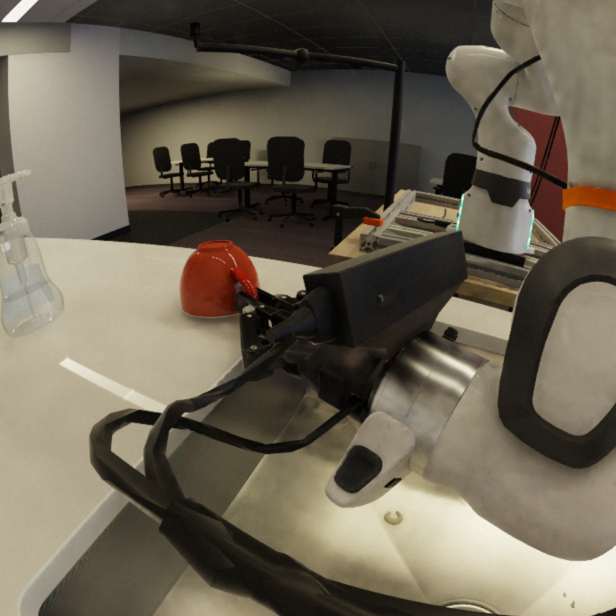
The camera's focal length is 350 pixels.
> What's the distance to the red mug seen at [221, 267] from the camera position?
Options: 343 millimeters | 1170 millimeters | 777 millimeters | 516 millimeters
343 millimeters
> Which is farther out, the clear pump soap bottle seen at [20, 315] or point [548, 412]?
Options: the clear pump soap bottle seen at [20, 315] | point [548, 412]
the clear pump soap bottle seen at [20, 315]
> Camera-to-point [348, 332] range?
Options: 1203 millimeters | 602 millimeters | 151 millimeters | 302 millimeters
151 millimeters
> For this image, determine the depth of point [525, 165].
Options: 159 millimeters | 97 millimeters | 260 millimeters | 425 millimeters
260 millimeters
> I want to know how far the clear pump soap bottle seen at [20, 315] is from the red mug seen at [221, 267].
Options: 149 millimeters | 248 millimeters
248 millimeters
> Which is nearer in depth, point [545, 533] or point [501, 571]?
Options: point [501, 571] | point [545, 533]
point [545, 533]
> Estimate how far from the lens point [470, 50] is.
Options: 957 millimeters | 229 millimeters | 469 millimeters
469 millimeters
